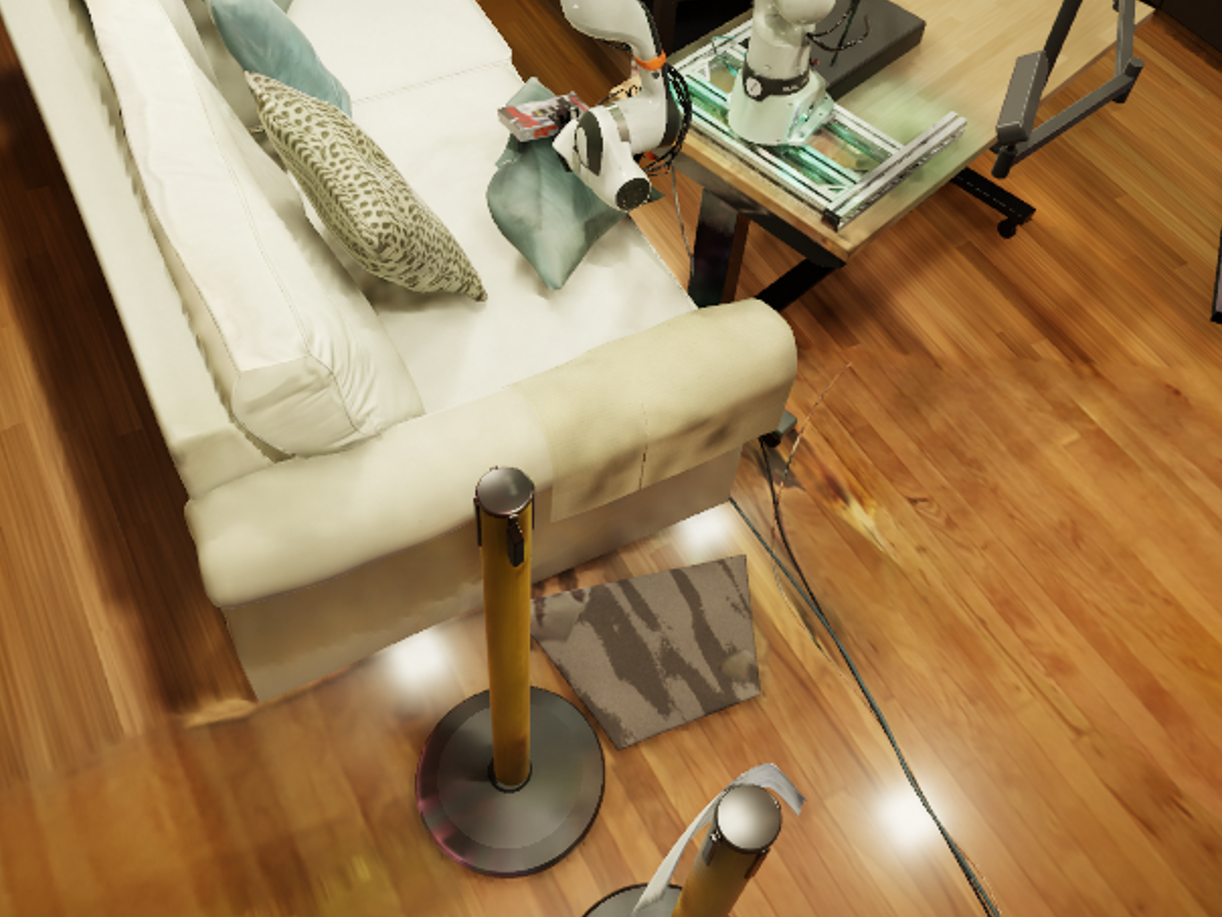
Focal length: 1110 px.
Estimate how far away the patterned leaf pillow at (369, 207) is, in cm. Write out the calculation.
Real span ≈ 49.6 cm
Edges: (255, 73), (440, 291)
Apparent span = √((440 - 255)² + (291 - 73)²) = 286 px
Distance = focal length · real span / apparent span = 1110 · 49.6 / 286 = 192.5 cm
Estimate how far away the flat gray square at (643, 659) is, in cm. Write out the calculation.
Real span ≈ 40.4 cm
Edges: (562, 677), (754, 636)
Apparent span = √((754 - 562)² + (677 - 636)²) = 196 px
Distance = focal length · real span / apparent span = 1110 · 40.4 / 196 = 228.8 cm
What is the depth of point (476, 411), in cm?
183.2
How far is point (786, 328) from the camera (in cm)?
200.6
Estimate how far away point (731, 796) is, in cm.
111.5
